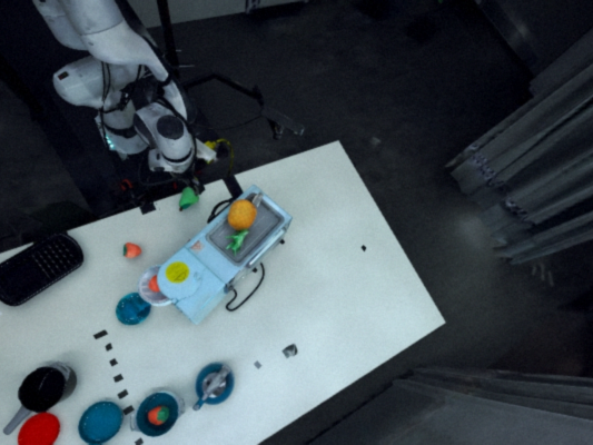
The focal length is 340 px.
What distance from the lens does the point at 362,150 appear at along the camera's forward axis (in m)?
2.51

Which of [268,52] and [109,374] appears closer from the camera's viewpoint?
[109,374]

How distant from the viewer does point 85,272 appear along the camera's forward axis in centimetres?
117.7

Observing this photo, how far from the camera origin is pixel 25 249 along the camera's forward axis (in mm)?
1144

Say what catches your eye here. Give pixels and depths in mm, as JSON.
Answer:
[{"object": "light blue machine", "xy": [209, 280], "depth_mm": 1030}, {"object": "teal plate", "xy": [131, 309], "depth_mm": 1155}, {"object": "black tray", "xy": [7, 282], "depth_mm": 1128}, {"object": "teal pot", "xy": [149, 405], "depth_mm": 1068}, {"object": "orange pineapple plush", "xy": [240, 223], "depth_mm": 1053}]

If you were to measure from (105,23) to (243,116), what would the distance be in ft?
5.56

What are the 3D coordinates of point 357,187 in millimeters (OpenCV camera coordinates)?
(273, -155, 1486)

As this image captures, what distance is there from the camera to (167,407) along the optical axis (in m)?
1.05

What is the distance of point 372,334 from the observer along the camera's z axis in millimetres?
1264

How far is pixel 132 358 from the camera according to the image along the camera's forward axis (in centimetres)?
110.9

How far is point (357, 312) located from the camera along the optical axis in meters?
1.28

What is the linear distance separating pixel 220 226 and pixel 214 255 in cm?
9.9

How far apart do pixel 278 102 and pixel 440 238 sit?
1533 mm

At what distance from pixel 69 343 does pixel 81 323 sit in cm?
6.4

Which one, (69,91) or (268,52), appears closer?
(69,91)

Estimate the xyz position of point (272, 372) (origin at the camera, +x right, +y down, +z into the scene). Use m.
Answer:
(-0.080, 0.509, 1.161)

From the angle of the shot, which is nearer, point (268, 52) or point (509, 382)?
point (509, 382)

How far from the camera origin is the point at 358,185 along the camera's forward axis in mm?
1491
